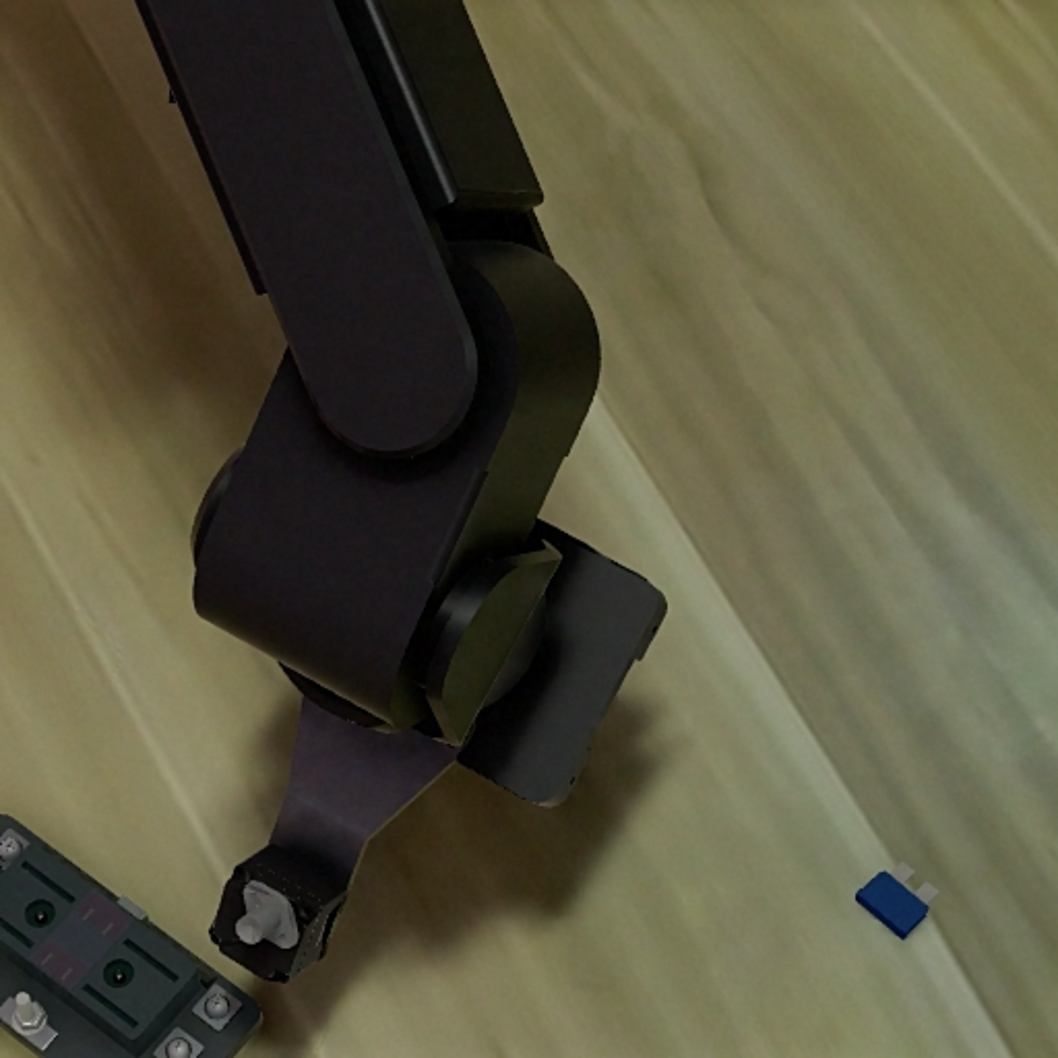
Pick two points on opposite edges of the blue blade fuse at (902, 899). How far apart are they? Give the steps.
Real size ~ 1.8 cm
Endpoints: (874, 876), (923, 917)
Apparent size = sqrt((923 - 874)**2 + (917 - 876)**2) = 64 px
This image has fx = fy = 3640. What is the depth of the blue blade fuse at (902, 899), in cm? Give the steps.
Distance = focal length * real size / apparent size = 3640 * 1.8 / 64 = 102.4 cm
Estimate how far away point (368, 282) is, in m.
0.835
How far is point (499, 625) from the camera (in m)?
0.880
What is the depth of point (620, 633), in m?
0.951
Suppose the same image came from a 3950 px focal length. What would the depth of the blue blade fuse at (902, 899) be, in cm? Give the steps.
Distance = focal length * real size / apparent size = 3950 * 1.8 / 64 = 111.1 cm
